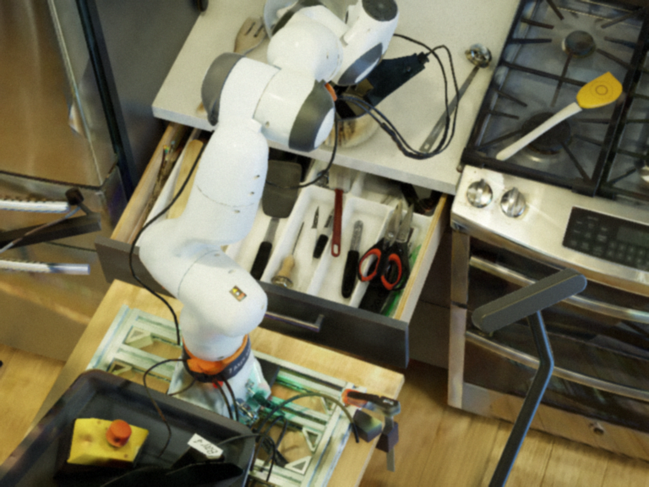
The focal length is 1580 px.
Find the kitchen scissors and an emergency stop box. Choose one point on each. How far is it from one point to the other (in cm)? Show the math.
Kitchen scissors: pixel (392, 229), depth: about 324.5 cm
Emergency stop box: pixel (95, 441), depth: about 263.2 cm
Offset across the image: about 63.4 cm
Depth offset = 324.5 - 263.2 = 61.3 cm
Distance = sqrt(offset across the image^2 + depth offset^2) = sqrt(63.4^2 + 61.3^2) = 88.2 cm
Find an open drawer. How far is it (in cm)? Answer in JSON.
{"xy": [375, 341], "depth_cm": 311.9}
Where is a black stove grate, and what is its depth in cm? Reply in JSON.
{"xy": [468, 154], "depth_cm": 314.3}
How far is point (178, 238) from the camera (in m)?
2.562
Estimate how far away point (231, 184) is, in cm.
246.0
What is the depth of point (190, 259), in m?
2.591
